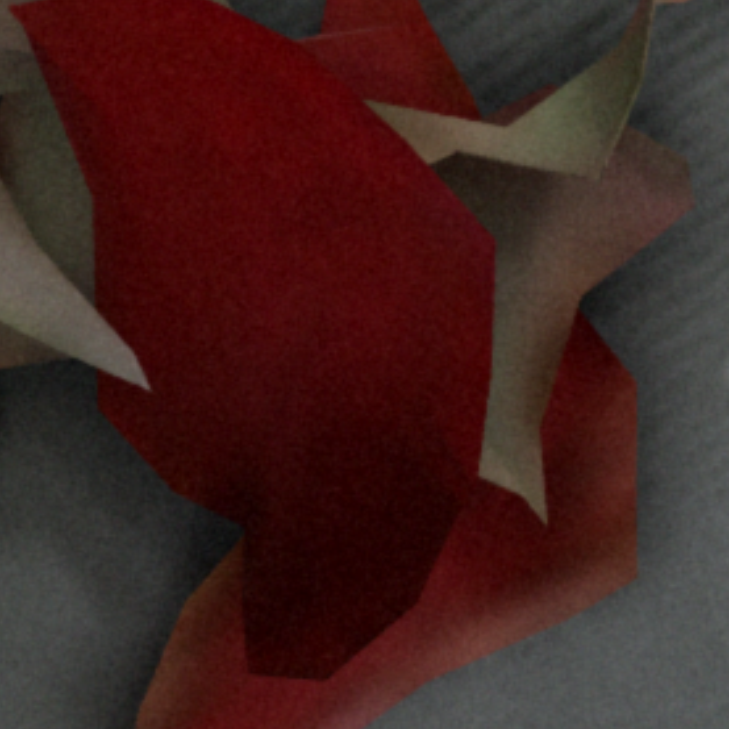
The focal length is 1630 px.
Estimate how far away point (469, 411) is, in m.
0.152
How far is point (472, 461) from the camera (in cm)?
15.1
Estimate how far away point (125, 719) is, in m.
0.187
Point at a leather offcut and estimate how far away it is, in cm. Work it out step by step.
Location: (356, 430)
Edges: (226, 8), (368, 643)
Apparent size = √((368 − 226)² + (643 − 8)²) = 651 px
Real size ≈ 6.4 cm
Depth = focal length × real size ÷ apparent size = 1630 × 6.4 ÷ 651 = 16.0 cm
